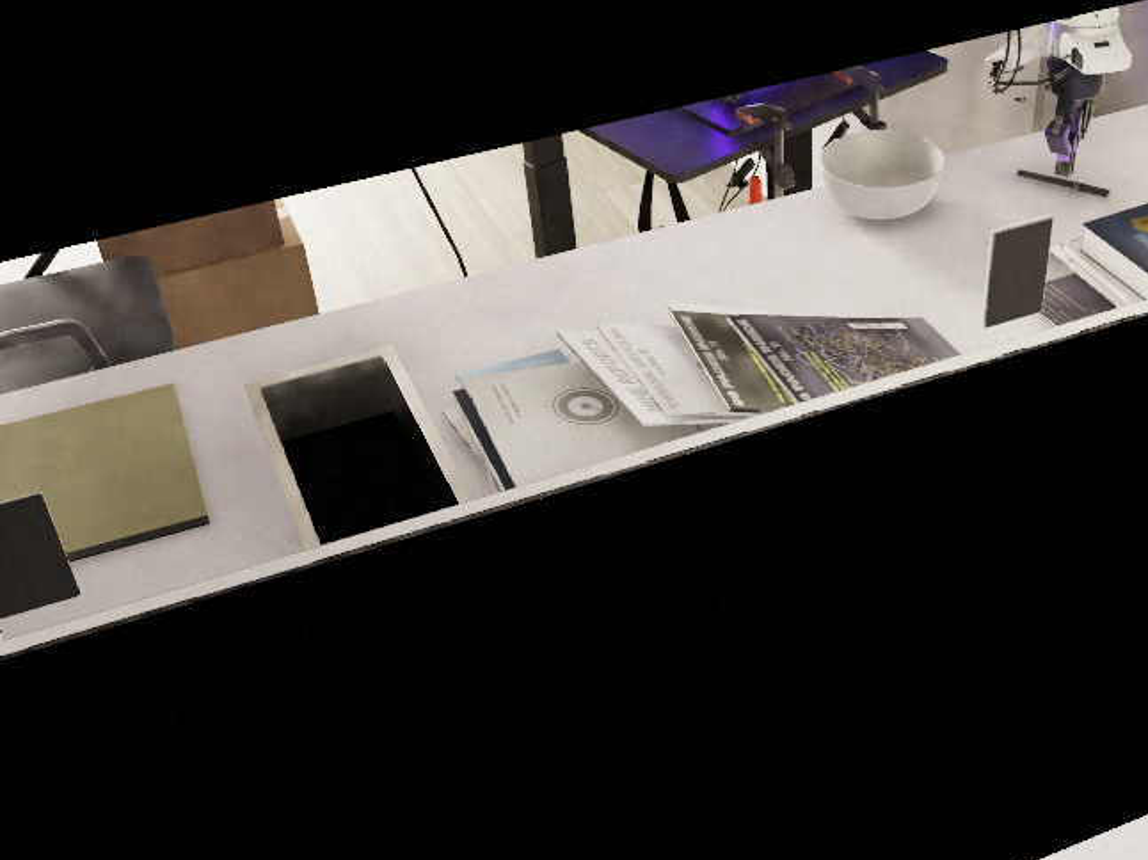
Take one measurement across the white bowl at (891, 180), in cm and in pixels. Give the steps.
Real size ≈ 15.9 cm
Opposite edges: (823, 174), (941, 174)
Size in the image = 941 − 823 = 118 px
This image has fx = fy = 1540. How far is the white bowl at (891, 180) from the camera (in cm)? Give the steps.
Distance = focal length × real size / size in the image = 1540 × 15.9 / 118 = 207.5 cm
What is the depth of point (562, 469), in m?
1.586
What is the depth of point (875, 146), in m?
2.194
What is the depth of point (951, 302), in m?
1.949
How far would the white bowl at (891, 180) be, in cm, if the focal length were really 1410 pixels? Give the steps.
Distance = focal length × real size / size in the image = 1410 × 15.9 / 118 = 190.0 cm
